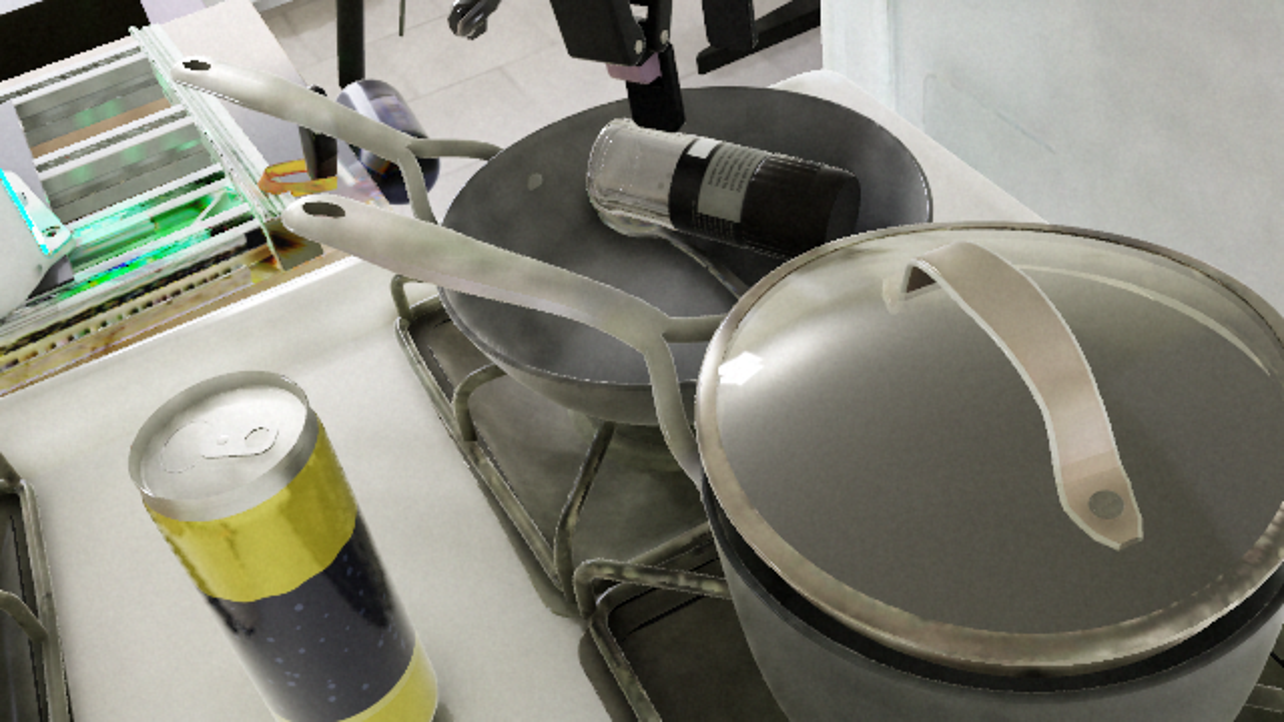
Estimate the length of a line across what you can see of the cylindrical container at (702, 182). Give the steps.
Actual size ≈ 4.2 cm
Endpoints: (690, 234), (714, 139)
Apparent size = √((714 - 690)² + (234 - 139)²) = 98 px
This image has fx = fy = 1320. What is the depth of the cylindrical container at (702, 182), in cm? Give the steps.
Depth = focal length × actual size / apparent size = 1320 × 4.2 / 98 = 56.6 cm
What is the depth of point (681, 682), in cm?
48.6
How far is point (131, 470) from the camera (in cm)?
37.8
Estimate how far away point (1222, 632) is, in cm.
40.0
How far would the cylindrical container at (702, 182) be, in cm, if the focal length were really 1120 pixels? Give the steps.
Depth = focal length × actual size / apparent size = 1120 × 4.2 / 98 = 48.0 cm
